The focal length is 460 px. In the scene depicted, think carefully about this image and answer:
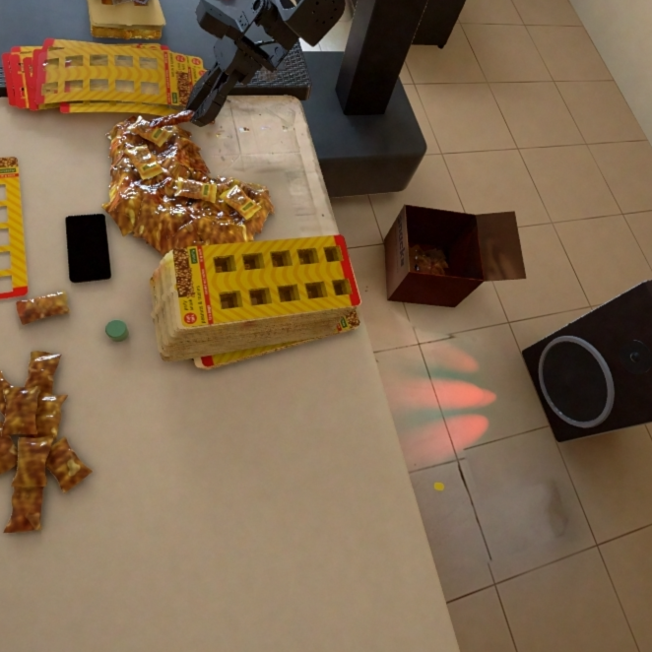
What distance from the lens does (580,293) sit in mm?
2124

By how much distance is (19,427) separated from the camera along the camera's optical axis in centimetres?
77.4

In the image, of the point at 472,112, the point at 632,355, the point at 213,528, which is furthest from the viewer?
the point at 472,112

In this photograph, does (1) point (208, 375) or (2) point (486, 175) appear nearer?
(1) point (208, 375)

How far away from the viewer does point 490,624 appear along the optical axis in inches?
59.64

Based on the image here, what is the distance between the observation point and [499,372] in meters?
1.882

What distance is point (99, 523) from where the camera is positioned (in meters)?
0.764

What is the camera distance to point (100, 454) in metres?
0.804

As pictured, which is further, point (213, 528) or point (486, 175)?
point (486, 175)

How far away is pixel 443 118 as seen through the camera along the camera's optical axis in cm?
237.3

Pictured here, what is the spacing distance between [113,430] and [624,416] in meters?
1.527

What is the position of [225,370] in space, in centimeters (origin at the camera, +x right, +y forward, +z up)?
(-20.0, 90.5, -8.9)

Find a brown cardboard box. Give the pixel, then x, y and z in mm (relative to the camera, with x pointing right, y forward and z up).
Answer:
(467, 239), at (584, 1886, 355)

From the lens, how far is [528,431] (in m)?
1.808

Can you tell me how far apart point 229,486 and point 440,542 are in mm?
1062

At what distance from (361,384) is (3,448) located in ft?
2.126

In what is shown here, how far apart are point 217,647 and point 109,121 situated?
1104mm

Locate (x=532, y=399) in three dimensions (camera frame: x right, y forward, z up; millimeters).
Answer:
(851, 1866, -303)
